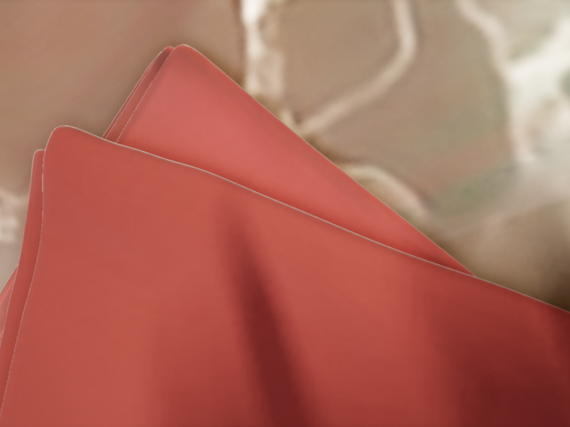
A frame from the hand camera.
The distance from the camera to the point at <34, 292> is 0.215 m.
The depth gap between the point at <301, 293> and the farther point at <94, 344> is 0.033 m.
The 3D distance between the point at <94, 344> and the point at <301, 293> comes to 0.073 m.
From the viewpoint of this photo, the point at <169, 191> is 0.186 m away.
